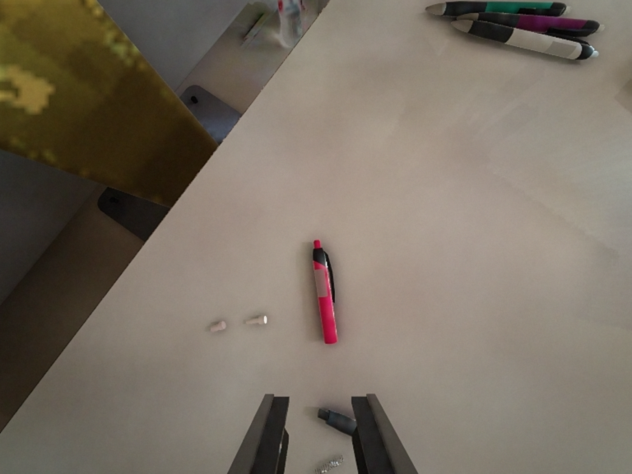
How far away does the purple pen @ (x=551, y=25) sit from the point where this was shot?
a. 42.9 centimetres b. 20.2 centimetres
b.
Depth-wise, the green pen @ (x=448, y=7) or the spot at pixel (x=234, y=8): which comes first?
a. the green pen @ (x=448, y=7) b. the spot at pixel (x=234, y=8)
a.
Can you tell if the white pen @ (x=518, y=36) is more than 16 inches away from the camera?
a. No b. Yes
a.
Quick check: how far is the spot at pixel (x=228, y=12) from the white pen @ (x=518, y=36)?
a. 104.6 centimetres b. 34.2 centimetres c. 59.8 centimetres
c.
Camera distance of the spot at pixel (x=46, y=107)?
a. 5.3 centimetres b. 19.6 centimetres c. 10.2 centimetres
b.
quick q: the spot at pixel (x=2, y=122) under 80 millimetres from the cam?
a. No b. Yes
a.
